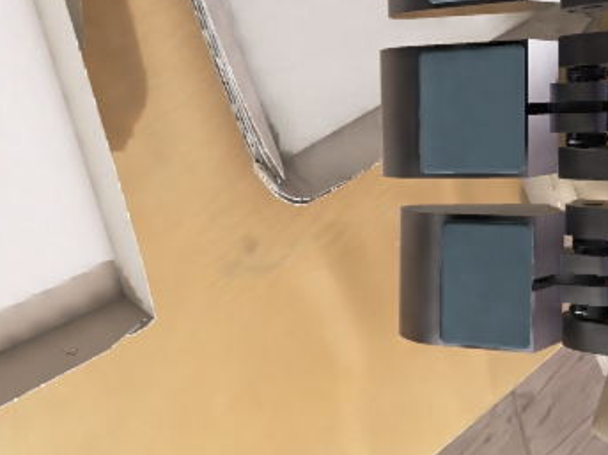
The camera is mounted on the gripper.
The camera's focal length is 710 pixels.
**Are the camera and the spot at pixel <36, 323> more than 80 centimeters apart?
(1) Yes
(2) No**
(2)

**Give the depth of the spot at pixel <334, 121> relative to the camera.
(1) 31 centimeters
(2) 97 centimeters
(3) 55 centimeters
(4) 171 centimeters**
(3)

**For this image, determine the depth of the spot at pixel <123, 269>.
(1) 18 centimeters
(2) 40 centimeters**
(2)

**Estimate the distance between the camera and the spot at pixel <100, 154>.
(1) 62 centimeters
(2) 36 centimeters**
(2)

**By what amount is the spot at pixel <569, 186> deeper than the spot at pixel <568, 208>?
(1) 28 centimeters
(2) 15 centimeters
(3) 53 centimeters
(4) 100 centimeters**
(3)

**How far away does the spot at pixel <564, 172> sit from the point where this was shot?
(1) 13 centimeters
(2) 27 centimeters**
(1)

